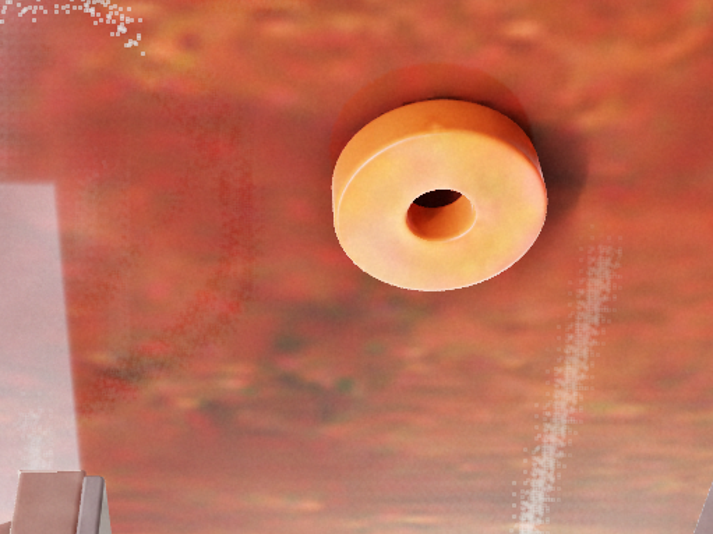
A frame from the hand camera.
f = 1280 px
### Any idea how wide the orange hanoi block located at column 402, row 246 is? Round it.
Approx. 3 cm

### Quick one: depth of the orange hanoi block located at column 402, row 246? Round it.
Approx. 19 cm

